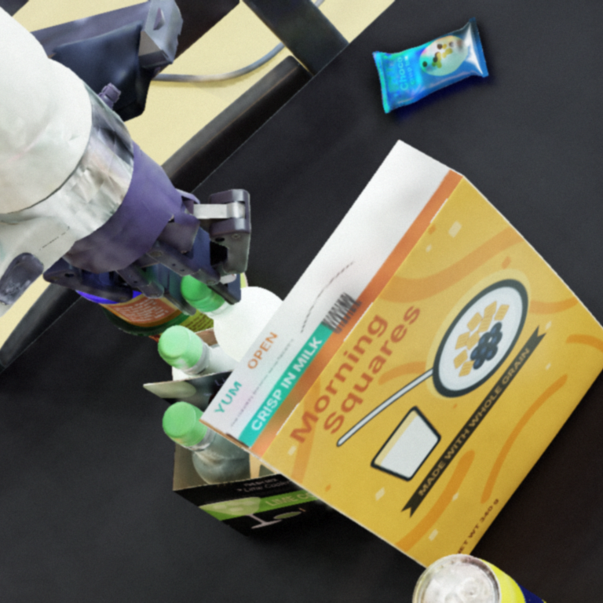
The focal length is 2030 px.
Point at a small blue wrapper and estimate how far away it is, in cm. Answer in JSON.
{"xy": [463, 49], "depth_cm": 148.1}
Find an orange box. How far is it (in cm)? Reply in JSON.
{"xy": [487, 341], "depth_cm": 121.7}
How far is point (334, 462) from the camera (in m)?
1.169
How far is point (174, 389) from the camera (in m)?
1.317
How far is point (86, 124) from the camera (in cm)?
104.1
